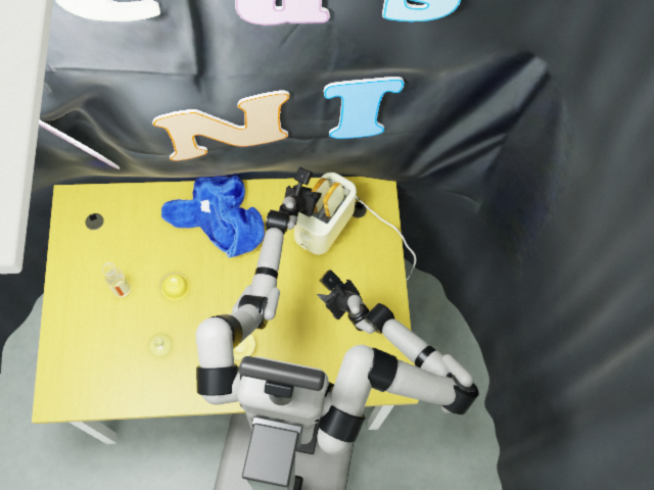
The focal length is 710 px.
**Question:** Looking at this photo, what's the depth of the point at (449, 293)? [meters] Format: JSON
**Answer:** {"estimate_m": 3.06}

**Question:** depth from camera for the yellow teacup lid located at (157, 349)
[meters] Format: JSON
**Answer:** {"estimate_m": 2.20}

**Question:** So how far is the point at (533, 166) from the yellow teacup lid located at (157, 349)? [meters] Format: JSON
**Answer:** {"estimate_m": 1.29}

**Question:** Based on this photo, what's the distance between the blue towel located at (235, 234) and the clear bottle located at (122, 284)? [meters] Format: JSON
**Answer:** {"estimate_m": 0.39}

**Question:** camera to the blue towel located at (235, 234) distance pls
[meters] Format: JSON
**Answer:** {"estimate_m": 2.30}

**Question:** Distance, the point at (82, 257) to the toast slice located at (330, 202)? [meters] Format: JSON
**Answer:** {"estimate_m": 0.83}

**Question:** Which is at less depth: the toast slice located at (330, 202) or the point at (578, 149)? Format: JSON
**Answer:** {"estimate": "point at (578, 149)"}

